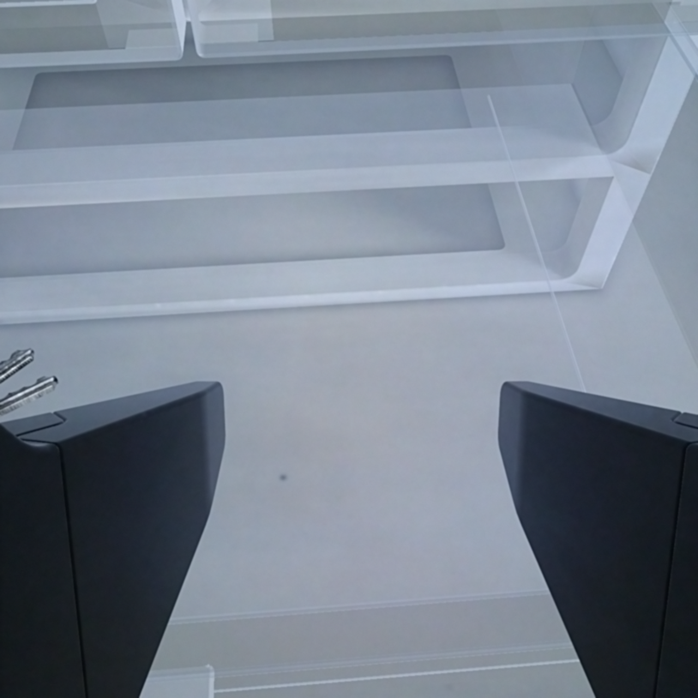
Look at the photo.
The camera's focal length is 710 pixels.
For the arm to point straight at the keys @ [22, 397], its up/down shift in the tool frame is 25 mm down.
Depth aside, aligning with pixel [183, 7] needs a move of 53 mm to the left and 87 mm up.
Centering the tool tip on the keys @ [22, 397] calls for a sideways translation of 96 mm to the left.
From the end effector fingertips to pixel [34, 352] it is 144 mm.
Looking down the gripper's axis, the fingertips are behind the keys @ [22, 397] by 89 mm.
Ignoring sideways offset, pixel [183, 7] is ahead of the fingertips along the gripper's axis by 133 mm.
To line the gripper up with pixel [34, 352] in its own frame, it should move 99 mm to the left and 16 mm down.
